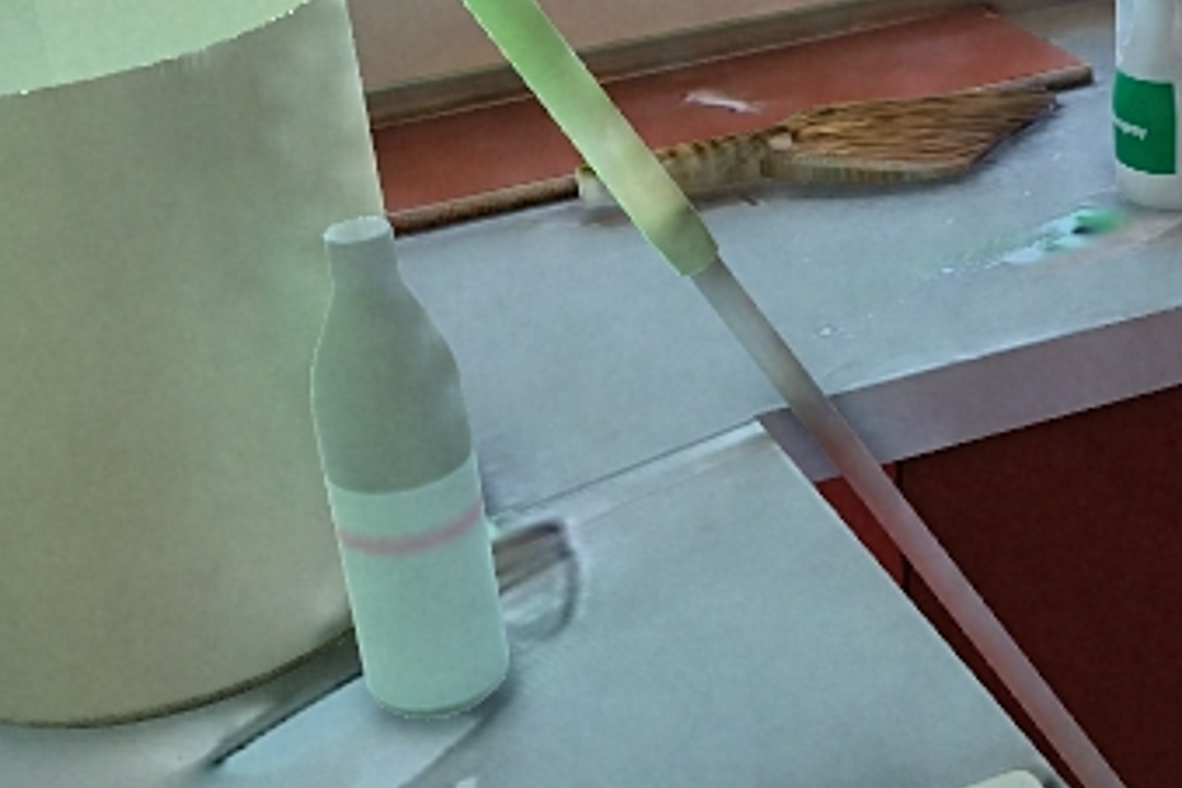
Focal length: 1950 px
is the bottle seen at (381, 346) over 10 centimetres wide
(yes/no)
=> No.
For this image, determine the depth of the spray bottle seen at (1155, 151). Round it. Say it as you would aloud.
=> One hundred twenty-eight centimetres.
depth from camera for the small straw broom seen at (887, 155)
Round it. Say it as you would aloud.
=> One hundred thirty-nine centimetres.
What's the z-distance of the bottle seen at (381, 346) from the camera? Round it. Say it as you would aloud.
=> Seventy-nine centimetres.
